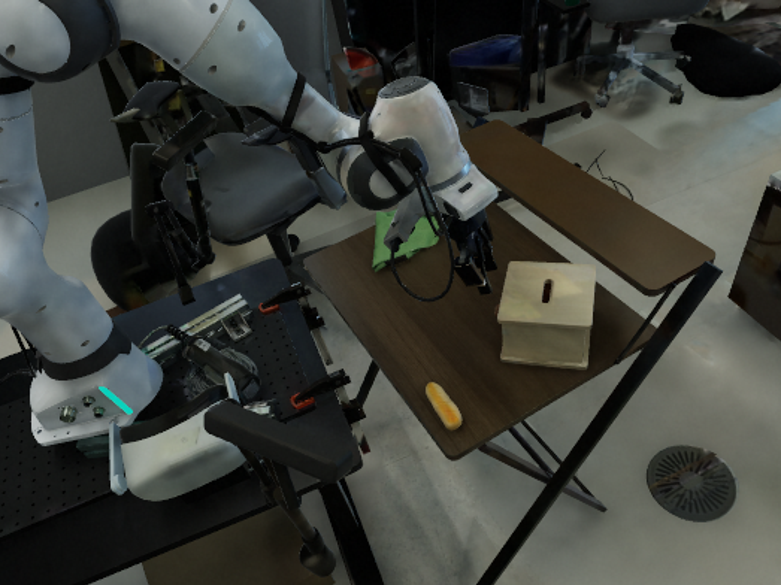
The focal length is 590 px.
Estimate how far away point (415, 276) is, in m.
1.231
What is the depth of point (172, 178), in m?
2.018
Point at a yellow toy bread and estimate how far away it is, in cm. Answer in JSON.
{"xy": [433, 393], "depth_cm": 99.9}
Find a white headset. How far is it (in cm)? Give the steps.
Position in the image: (175, 460)
Edges: (163, 414), (195, 487)
Span in pixels = √((195 − 163)² + (487 − 414)²) = 80 px
Physical span ≈ 12.1 cm
Depth = focal length × physical span ÷ span in pixels = 590 × 12.1 ÷ 80 = 89.2 cm
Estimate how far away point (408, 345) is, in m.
1.109
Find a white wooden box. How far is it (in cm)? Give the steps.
Position in the image: (559, 332)
Edges: (539, 365), (547, 262)
Span in pixels = √((547 − 539)² + (365 − 262)²) = 103 px
Physical span ≈ 18.2 cm
Depth = focal length × physical span ÷ span in pixels = 590 × 18.2 ÷ 103 = 104.3 cm
